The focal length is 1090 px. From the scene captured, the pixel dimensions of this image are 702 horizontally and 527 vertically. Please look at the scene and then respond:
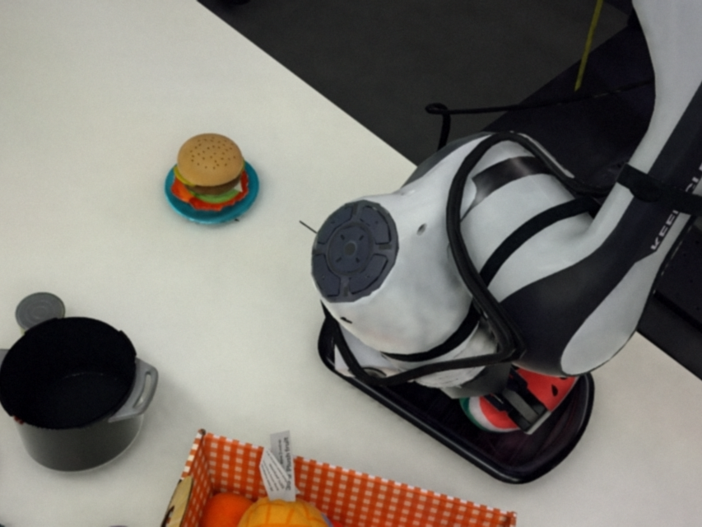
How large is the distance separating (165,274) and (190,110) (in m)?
0.229

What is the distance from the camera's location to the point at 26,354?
3.087 feet

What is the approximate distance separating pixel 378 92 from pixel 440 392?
1427 millimetres

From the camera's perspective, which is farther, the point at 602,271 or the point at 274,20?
the point at 274,20

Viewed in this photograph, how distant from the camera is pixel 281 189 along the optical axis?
3.811ft

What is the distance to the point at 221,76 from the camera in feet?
4.125

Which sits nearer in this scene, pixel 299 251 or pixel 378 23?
pixel 299 251

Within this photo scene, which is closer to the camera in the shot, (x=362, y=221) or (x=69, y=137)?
(x=362, y=221)

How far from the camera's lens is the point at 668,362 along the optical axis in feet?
3.517

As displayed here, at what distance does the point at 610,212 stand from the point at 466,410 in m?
0.348

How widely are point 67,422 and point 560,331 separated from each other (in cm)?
49.2

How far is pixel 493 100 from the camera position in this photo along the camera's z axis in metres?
2.380

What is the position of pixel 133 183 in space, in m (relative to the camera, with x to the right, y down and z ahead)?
(-0.229, -0.085, 1.149)

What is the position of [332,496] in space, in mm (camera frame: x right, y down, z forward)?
(-15, 188, 880)

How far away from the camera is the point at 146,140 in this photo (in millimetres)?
1187

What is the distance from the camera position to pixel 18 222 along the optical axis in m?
1.103

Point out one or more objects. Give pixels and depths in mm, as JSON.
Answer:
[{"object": "black pot", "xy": [86, 416], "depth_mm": 971}, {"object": "hamburger toy", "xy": [217, 184], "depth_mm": 1092}]

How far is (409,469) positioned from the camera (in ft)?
3.203
